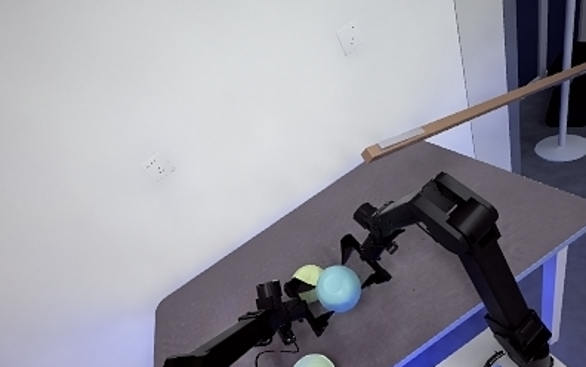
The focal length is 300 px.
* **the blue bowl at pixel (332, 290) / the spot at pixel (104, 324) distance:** 1.079 m
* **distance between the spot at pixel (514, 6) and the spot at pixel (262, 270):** 1.599 m
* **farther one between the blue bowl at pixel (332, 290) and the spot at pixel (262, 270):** The spot at pixel (262, 270)
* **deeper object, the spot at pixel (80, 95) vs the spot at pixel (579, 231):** The spot at pixel (80, 95)
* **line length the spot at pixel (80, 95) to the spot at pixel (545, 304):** 1.734 m
